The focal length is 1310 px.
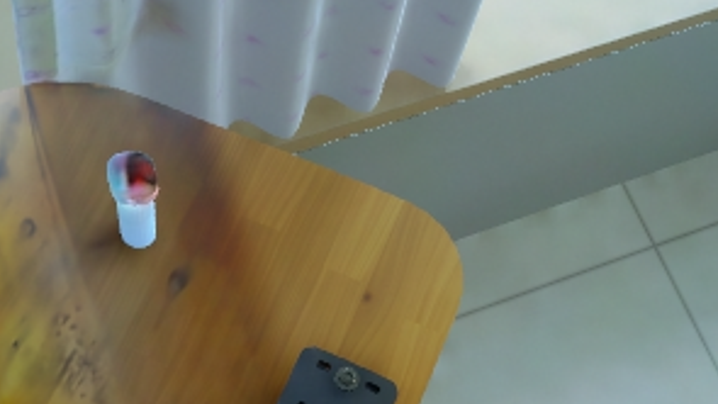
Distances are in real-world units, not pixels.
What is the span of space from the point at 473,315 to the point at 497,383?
0.308ft

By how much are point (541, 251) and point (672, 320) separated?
19.3 centimetres

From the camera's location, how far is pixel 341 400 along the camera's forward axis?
2.776ft

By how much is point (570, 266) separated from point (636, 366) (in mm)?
155

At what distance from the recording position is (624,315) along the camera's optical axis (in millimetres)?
1729

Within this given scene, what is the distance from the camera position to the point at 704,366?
1.72 m

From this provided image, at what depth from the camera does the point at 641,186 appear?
1806 mm

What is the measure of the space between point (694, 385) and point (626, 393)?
0.09m

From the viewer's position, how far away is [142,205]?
0.83 metres

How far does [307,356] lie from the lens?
85.5cm

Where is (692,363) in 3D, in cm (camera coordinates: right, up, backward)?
(43.4, -21.1, -171.4)

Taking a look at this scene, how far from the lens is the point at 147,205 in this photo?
0.83 m

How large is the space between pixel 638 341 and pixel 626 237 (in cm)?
14.7

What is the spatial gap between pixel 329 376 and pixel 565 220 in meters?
0.97

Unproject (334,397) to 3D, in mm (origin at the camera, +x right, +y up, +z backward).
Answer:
(-16, -126, -846)

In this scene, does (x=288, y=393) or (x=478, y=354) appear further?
(x=478, y=354)

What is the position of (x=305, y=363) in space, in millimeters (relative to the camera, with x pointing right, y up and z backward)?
(-35, -105, -853)

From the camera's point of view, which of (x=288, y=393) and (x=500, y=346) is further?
(x=500, y=346)

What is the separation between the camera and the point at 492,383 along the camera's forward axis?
65.73 inches

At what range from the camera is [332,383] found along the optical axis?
0.85 metres

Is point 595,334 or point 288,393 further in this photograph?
point 595,334
